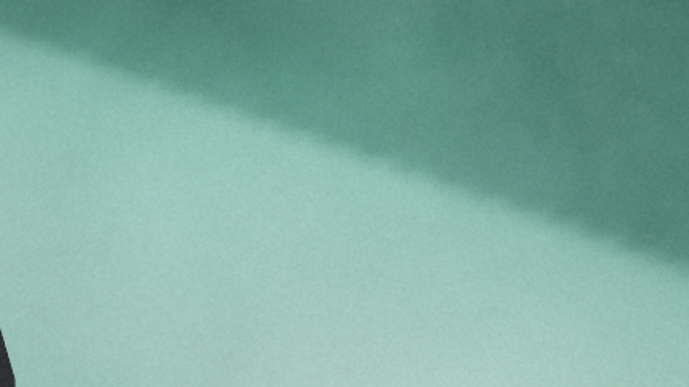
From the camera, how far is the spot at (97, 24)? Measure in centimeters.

86

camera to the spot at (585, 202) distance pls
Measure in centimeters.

68

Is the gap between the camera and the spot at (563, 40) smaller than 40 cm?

Nope

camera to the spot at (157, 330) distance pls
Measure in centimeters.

72

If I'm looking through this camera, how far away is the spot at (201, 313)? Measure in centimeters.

72

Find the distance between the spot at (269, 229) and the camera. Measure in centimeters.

73

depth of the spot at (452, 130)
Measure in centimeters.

74

